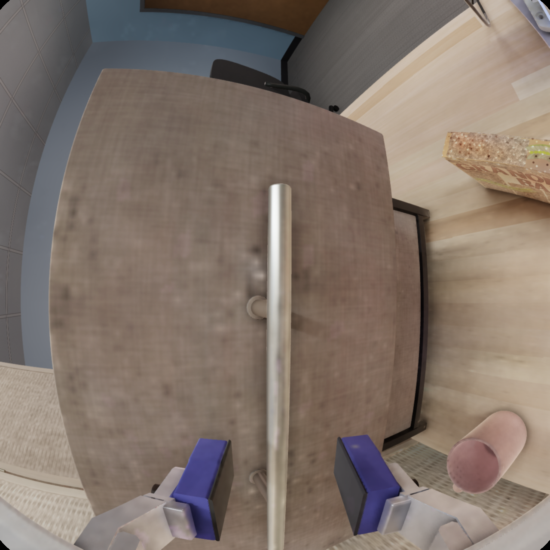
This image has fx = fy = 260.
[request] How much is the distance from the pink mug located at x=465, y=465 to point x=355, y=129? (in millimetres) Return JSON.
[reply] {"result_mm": 398}
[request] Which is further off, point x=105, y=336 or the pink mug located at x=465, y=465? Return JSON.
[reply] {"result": "pink mug located at x=465, y=465"}
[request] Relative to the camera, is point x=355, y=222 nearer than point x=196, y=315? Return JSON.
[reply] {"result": false}
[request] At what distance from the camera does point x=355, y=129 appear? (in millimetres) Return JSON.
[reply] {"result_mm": 158}
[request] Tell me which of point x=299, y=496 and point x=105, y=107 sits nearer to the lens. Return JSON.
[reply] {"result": "point x=105, y=107"}
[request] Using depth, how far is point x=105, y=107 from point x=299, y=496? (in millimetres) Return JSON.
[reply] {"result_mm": 248}
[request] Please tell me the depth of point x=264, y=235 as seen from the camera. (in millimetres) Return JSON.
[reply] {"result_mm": 126}
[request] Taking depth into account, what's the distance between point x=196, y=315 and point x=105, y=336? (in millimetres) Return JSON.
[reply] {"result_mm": 42}
